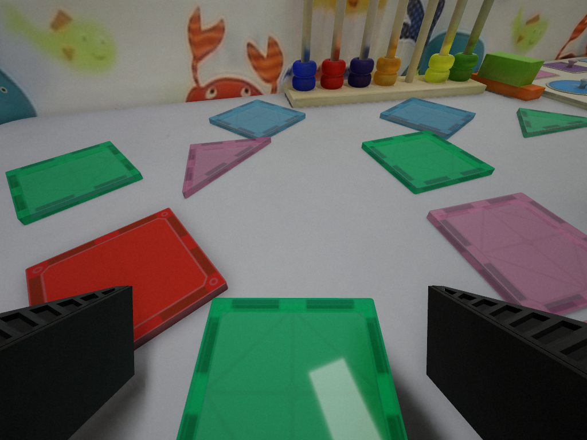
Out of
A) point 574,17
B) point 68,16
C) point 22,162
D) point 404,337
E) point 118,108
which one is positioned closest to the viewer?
point 404,337

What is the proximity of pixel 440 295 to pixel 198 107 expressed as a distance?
1.067 feet

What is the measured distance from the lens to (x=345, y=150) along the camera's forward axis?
23.1 cm

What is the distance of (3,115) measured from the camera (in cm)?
28.4

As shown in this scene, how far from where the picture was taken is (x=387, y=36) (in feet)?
1.130

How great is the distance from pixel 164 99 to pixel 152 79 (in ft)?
0.086

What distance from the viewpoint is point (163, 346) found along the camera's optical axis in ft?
0.354

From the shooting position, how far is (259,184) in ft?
0.634

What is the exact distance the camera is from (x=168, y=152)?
0.751 ft

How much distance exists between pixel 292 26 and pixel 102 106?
250mm

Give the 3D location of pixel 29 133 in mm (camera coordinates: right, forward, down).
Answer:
(-268, 258, -88)

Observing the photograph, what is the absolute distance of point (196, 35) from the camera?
28.2cm

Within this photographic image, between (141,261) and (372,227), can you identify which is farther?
(372,227)

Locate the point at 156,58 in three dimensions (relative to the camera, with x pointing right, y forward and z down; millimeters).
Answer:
(-156, 288, -183)

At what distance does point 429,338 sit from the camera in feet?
0.244

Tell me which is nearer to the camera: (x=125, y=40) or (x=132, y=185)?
(x=132, y=185)

